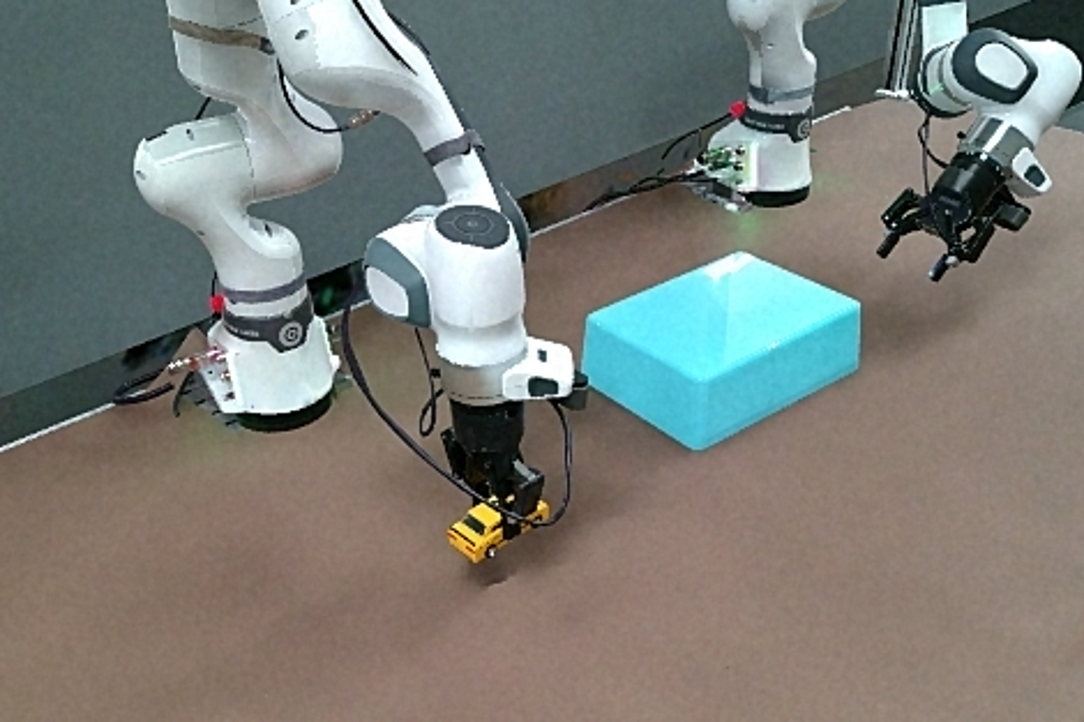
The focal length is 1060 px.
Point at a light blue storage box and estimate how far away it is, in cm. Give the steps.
Position in the image: (753, 347)
Edges: (610, 396), (846, 297)
Size in the image = √((846 − 610)² + (396 − 297)²) = 256 px
Actual size ≈ 34.8 cm
Depth = focal length × actual size ÷ size in the image = 1060 × 34.8 ÷ 256 = 144.1 cm
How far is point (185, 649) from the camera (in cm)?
113.0
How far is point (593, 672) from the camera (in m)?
1.062
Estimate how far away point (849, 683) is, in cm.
102.6
